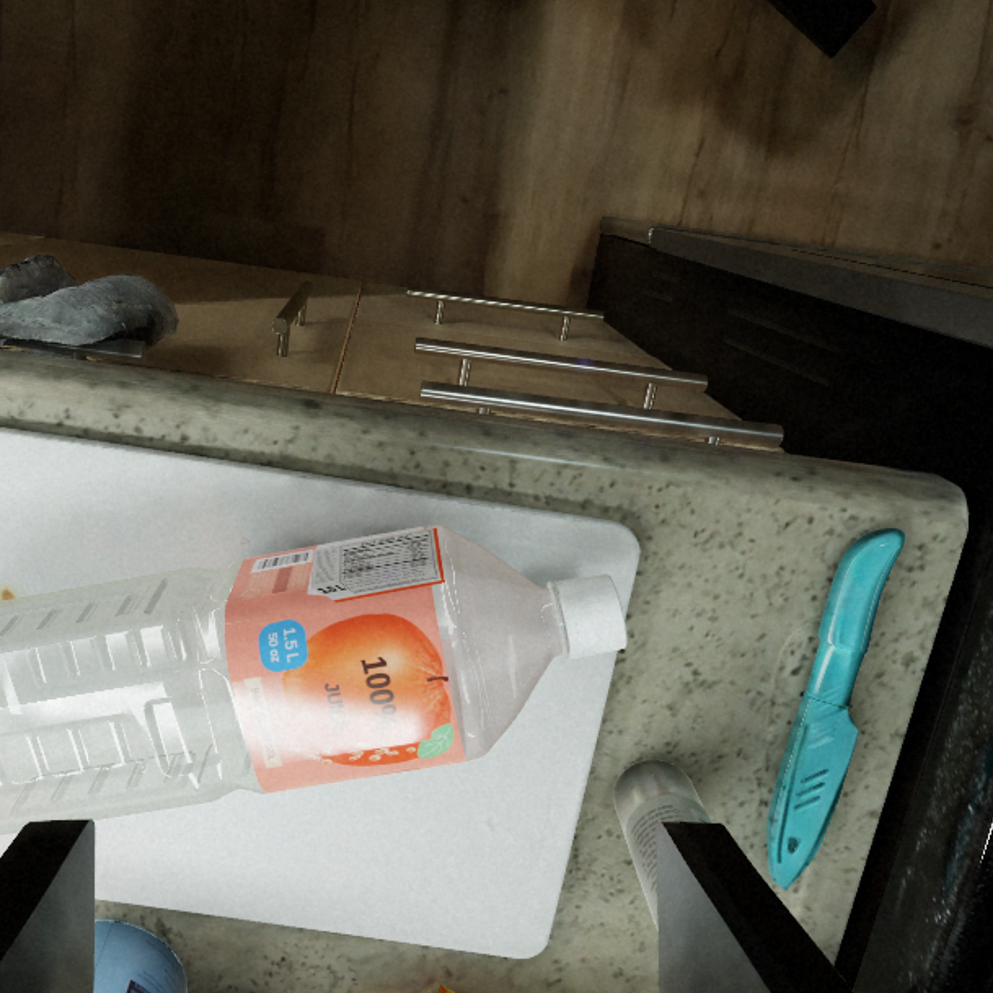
How far across, left or right, is the turquoise knife at column 874, row 548 from the jaws?
Right by 22.9 centimeters

How far across, left or right, is the grey towel at column 111, row 300 from the jaws?
Left by 15.3 centimeters

How far across, left or right, is the drawer handle at column 631, row 419 from the jaws?
Right by 14.3 centimeters

How far across, left or right, is the point at column 798, row 688 from the jaws?
Right by 20.9 centimeters

How far across, left or right, is the point at column 602, row 553 from the jaws?
Right by 10.6 centimeters

How far across, left or right, is the point at column 113, row 380 from the jaws?
Left by 12.3 centimeters

